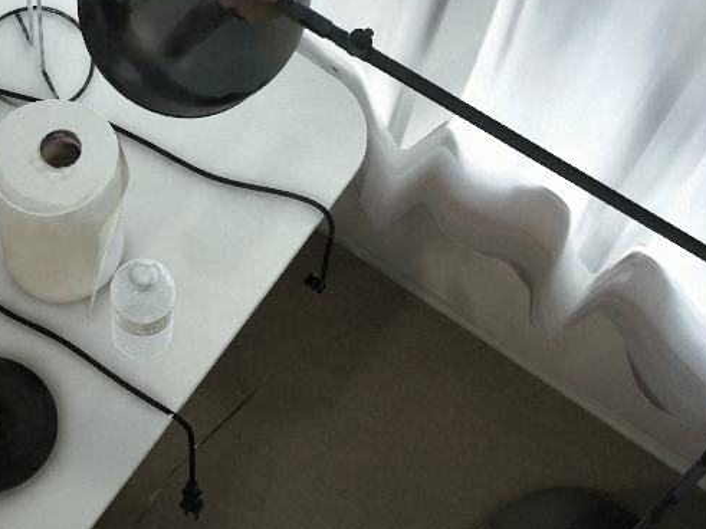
Q1. How much distance separates the camera from the white paper towel roll @ (75, 252)?
A) 4.4 feet B) 7.8 feet
A1. B) 7.8 feet

Q2. Depth of the desk lamp @ (199, 32) from the viewer?
A) 12.2 feet B) 6.5 feet C) 1.9 feet D) 3.5 feet
A2. B) 6.5 feet

Q3. how about point (97, 199), is it farther than 20 feet from the camera
A) Yes B) No
A3. B) No

Q4. What's the camera depth reading for point (272, 467)?
A) 27.7 feet B) 10.6 feet C) 17.2 feet
A4. B) 10.6 feet

Q5. How far off is the white paper towel roll @ (75, 252) from point (78, 184)?
A) 0.9 feet B) 1.7 feet C) 0.5 feet
A5. C) 0.5 feet

